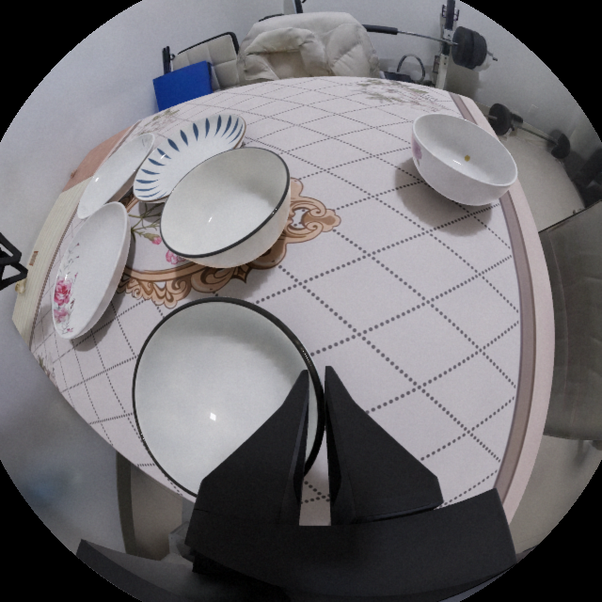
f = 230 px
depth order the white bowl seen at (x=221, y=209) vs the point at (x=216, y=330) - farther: white bowl seen at (x=221, y=209)
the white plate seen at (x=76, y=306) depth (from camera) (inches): 9.4
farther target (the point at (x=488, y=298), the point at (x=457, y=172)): point at (x=488, y=298)
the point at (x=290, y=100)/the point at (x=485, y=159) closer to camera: point at (x=485, y=159)
